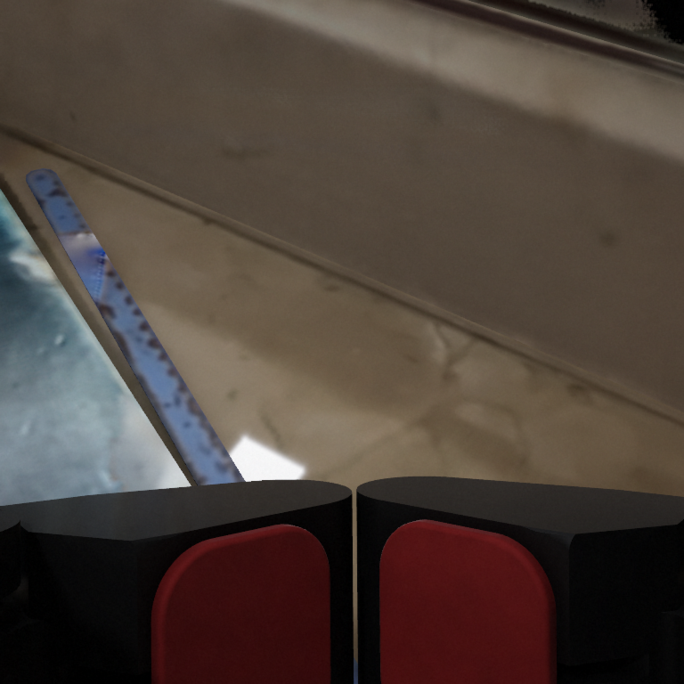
camera to the blue hacksaw blade at (146, 346) distance pls
Reply in plain English.
Close to 26.1 centimetres.

From the camera's point of view, is the surface at (289, 654) more than 6 centimetres away? Write 1 for yes and 0 for no.
1

Check if the surface at (314, 496) is closer to camera than the surface at (648, 558). Write 1 for yes and 0 for no.
0

